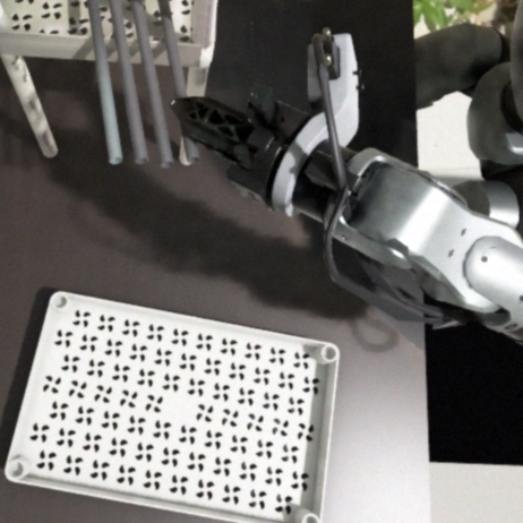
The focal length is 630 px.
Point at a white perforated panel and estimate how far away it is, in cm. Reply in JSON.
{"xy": [26, 459], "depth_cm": 61.0}
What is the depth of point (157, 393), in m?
0.649
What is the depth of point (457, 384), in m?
1.395
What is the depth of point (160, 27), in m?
0.532
